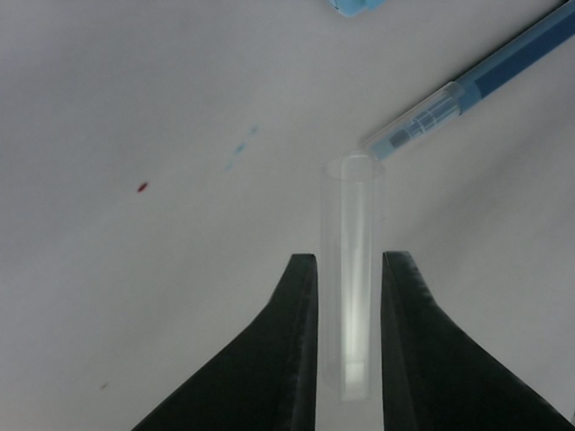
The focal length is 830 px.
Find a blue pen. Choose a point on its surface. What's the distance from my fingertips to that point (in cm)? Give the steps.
Where the fingertips would meet: pixel (349, 317), depth ≈ 17.0 cm
Blue pen: pixel (533, 42), depth ≈ 29.4 cm
Forward = object depth − fingertip depth = 29.4 − 17.0 = 12.4 cm
Right of the fingertips ≈ 6.6 cm
Down from the fingertips ≈ -8.2 cm
Straight-line distance = √(forward² + right² + down²) = √(12.4² + 6.6² + (-8.2)²) = 16.3 cm
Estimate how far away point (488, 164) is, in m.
0.346
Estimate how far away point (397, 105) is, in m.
0.283
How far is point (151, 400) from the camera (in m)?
0.302
